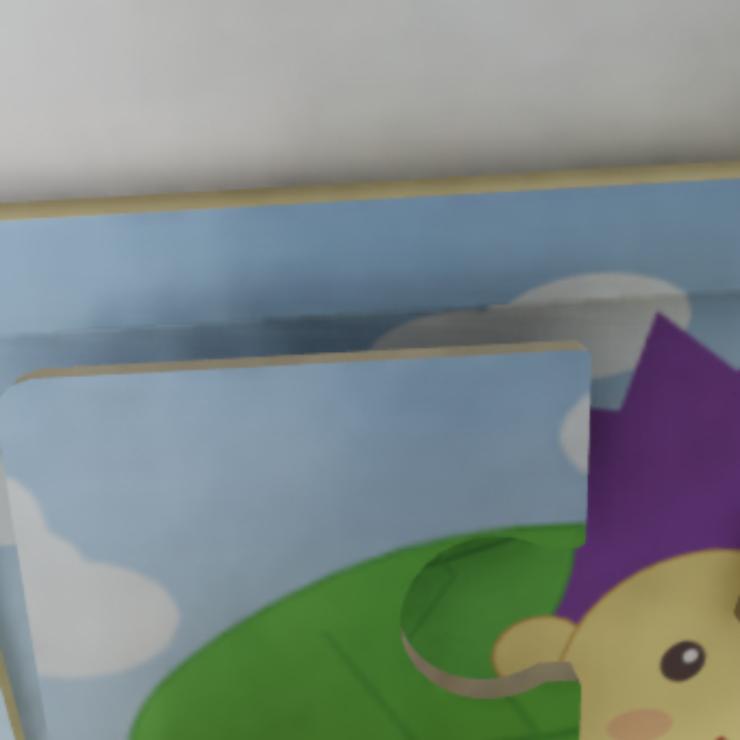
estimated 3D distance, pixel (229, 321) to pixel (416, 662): 0.03 meters
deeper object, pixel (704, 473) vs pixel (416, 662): Pixel (704, 473)
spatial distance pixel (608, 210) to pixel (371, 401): 0.03 meters
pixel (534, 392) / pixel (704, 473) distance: 0.04 meters
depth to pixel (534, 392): 0.07 meters
